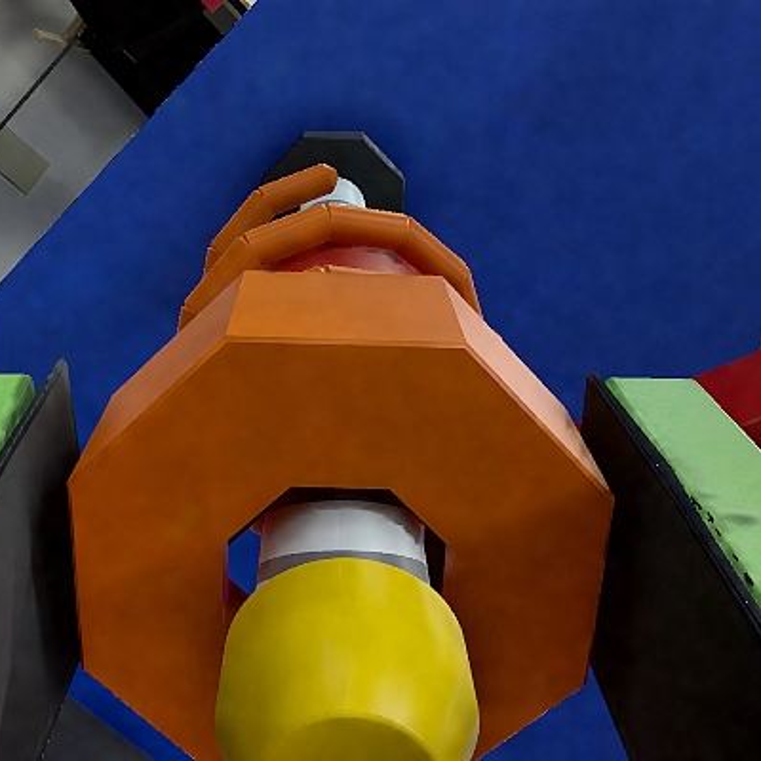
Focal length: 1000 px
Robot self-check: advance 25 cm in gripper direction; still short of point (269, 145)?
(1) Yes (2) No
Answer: (2) No
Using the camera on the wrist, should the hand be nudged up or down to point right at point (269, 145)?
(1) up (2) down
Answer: (1) up
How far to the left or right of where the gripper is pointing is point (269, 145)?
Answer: 0.9 cm to the left
